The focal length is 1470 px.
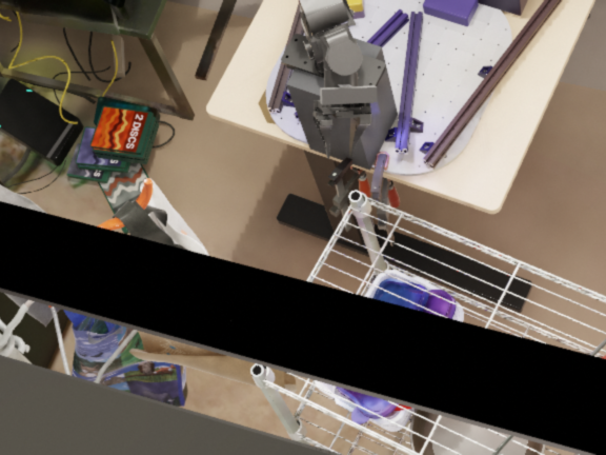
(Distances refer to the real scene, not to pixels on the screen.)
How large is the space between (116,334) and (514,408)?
195.2 cm

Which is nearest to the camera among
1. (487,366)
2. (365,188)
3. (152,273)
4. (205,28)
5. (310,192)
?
(487,366)

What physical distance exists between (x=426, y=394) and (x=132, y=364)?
208.3 cm

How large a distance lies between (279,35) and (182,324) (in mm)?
2220

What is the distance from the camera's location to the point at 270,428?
11.862ft

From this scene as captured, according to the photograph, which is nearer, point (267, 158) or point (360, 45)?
point (360, 45)

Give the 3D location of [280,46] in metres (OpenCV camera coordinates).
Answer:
(-0.050, -0.395, 3.229)

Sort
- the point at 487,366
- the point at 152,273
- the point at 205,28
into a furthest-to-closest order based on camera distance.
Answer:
the point at 205,28
the point at 152,273
the point at 487,366

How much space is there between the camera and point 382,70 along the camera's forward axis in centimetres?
281.2

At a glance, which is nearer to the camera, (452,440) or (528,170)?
(452,440)

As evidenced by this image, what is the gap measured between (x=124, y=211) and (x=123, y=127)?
1678 millimetres

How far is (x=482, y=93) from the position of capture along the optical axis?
10.003ft

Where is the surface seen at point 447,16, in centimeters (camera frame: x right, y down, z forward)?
(30.9, -45.0, 314.5)

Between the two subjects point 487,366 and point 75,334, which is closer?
point 487,366

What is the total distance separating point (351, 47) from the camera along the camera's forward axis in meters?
2.381

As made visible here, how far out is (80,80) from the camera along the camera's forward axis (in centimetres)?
414.5

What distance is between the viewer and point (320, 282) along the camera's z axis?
375.5 cm

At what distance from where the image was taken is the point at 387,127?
3057mm

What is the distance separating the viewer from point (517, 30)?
10.302 ft

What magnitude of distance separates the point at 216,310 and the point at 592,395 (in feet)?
0.908

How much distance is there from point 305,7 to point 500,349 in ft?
4.883

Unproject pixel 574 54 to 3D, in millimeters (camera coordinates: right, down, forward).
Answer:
(720, -458, 3900)

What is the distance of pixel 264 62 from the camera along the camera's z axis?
10.562 ft
